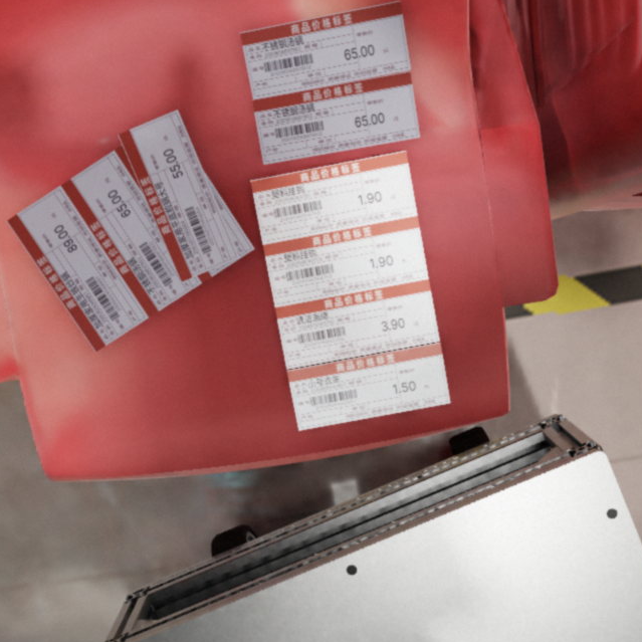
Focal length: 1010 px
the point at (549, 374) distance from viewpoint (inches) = 53
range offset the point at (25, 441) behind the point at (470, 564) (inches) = 16
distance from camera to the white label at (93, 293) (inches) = 24
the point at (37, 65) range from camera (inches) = 23
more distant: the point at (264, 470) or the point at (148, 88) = point at (264, 470)
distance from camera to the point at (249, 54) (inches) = 23
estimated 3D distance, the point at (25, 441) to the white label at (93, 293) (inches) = 32
